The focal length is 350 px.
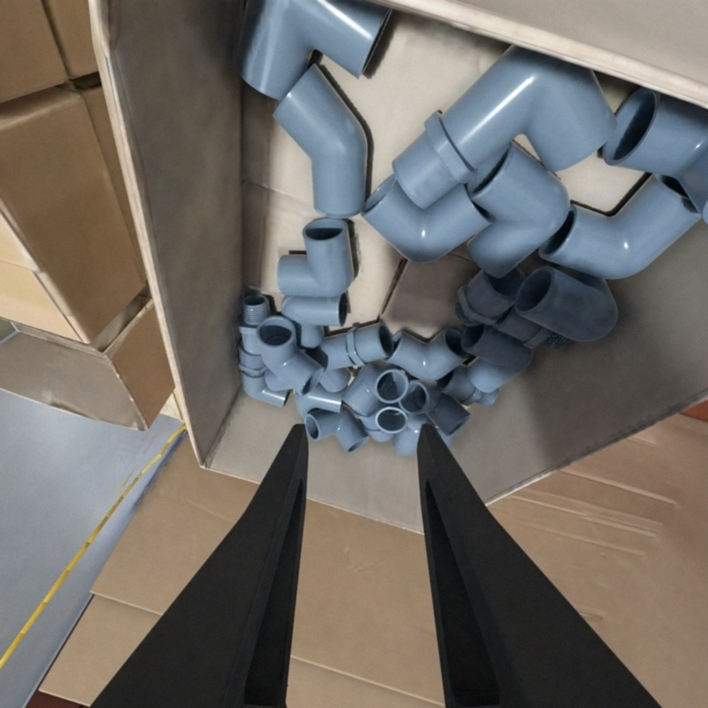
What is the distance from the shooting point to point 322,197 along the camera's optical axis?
16.6 cm

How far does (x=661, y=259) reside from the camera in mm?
167

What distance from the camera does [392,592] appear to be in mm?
634

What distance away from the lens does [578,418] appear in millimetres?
184

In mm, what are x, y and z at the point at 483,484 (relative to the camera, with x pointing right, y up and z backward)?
(91, -92, -249)

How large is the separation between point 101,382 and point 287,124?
0.848 ft

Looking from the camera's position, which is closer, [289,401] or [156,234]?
[156,234]

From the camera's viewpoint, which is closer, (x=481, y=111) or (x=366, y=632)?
(x=481, y=111)

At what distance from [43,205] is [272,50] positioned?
0.350 feet

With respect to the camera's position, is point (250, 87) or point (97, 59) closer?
point (97, 59)

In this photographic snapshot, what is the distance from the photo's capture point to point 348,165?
15.4 centimetres

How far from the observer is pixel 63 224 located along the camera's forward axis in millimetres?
151

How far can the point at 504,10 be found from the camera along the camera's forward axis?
6.6 centimetres

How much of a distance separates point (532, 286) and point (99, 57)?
184 millimetres

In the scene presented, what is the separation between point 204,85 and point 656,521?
1146 millimetres

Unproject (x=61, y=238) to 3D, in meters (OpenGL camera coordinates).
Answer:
(-0.126, 0.050, -0.151)

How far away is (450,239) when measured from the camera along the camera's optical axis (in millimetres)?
169
